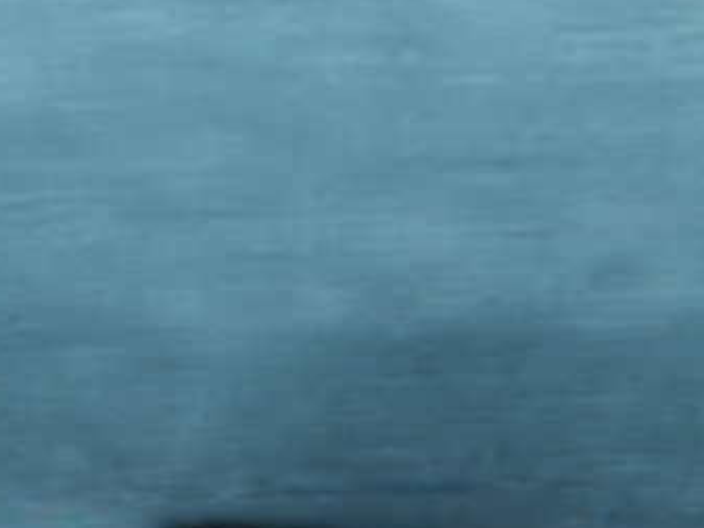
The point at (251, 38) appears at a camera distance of 27.0 cm.
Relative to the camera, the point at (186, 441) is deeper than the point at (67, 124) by 6.7 cm.
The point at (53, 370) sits 33.3 cm from the camera.
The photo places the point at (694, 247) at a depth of 30.8 cm.
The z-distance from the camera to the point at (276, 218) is 30.1 cm.
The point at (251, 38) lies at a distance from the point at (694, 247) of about 6.9 cm.
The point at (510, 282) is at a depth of 31.5 cm.
